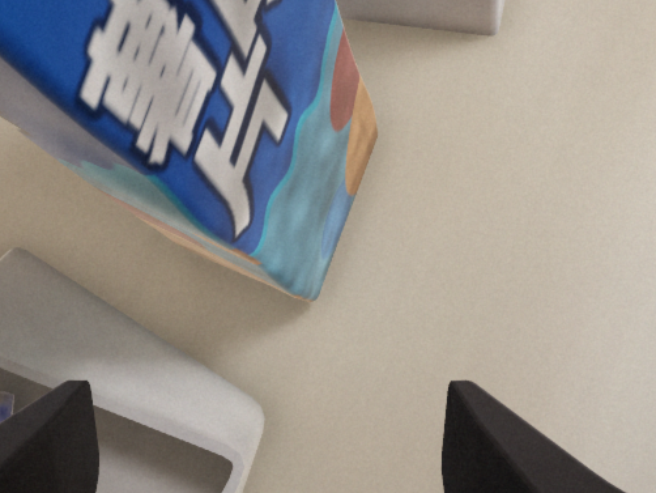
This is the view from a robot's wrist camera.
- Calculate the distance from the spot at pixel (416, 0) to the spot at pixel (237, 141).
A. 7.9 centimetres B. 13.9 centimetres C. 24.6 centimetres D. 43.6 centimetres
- B
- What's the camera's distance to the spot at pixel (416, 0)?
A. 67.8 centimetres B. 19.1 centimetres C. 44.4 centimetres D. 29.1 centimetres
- D
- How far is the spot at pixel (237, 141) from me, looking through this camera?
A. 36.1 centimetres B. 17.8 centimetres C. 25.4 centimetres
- B
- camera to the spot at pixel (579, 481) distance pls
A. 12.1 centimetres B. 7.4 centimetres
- B
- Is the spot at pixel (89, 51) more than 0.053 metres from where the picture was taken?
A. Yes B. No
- A
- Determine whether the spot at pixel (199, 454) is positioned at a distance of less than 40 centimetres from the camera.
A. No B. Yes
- B
